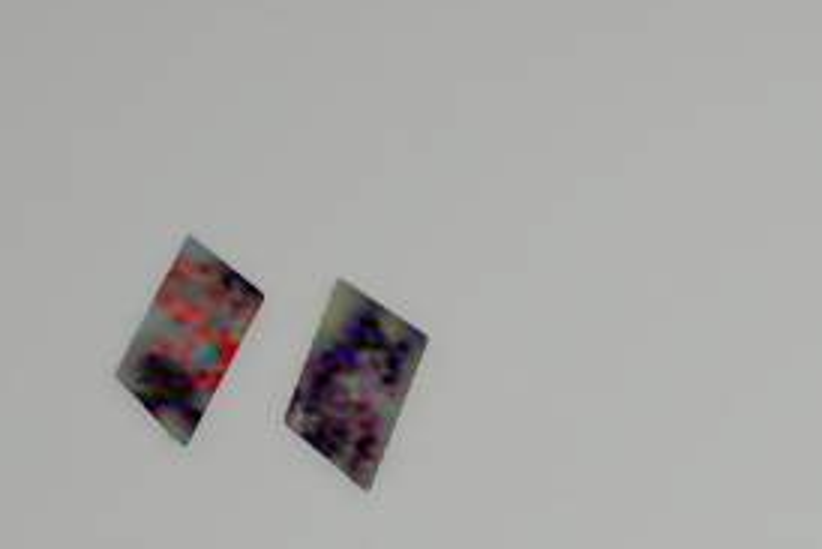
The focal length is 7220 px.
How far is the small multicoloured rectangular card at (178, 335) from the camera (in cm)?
235.8
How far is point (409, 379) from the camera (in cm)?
238.0
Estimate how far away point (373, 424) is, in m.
2.364
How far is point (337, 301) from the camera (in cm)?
239.4
